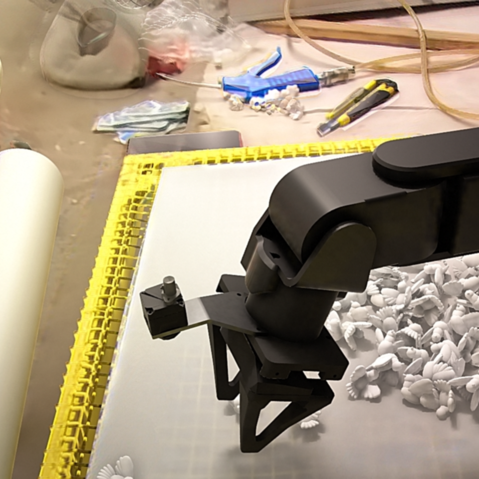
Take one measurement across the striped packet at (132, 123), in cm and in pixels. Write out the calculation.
Real span ≈ 13.8 cm
Endpoints: (97, 131), (189, 111)
Span in the image = sqrt((189 - 97)^2 + (131 - 111)^2) = 94 px
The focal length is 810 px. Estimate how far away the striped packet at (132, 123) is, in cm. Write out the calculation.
Distance = focal length * real span / span in the image = 810 * 13.8 / 94 = 118.9 cm
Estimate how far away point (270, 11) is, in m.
1.432
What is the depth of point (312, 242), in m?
0.505
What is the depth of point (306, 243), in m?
0.504
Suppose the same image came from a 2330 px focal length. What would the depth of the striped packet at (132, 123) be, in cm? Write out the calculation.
Distance = focal length * real span / span in the image = 2330 * 13.8 / 94 = 342.1 cm
